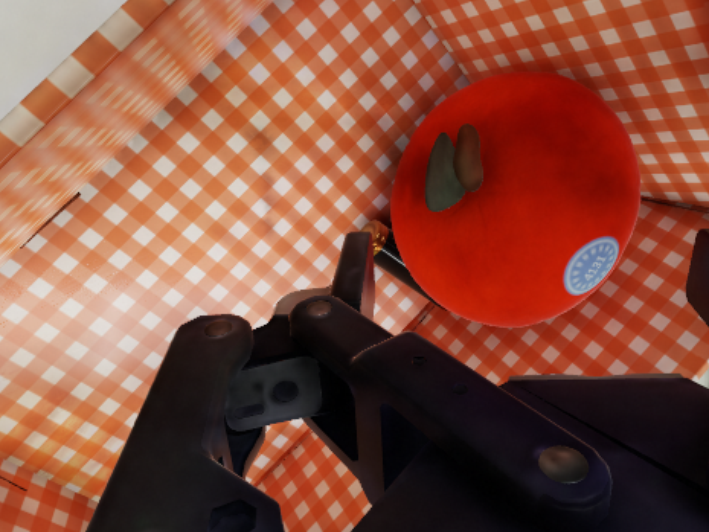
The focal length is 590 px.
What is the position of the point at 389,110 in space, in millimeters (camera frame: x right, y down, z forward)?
(13, -57, 211)

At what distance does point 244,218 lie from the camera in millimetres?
207

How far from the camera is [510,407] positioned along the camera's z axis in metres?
0.081

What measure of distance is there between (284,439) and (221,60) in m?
0.147

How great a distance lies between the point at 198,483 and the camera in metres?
0.079

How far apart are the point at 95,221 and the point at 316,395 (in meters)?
0.110

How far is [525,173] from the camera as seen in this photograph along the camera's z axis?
0.163 meters

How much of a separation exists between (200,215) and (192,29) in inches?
3.40

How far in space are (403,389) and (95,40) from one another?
72 mm

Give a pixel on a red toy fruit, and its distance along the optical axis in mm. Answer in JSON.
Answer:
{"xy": [517, 162], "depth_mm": 165}

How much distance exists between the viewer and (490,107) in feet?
0.563

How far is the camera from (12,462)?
0.207m

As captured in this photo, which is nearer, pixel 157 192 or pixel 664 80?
pixel 664 80

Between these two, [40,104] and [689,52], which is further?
[689,52]

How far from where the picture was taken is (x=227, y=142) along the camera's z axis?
19.6cm

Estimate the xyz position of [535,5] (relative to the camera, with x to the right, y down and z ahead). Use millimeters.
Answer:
(54, -78, 167)

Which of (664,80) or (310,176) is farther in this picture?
(310,176)

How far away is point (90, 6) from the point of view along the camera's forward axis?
17.7 centimetres
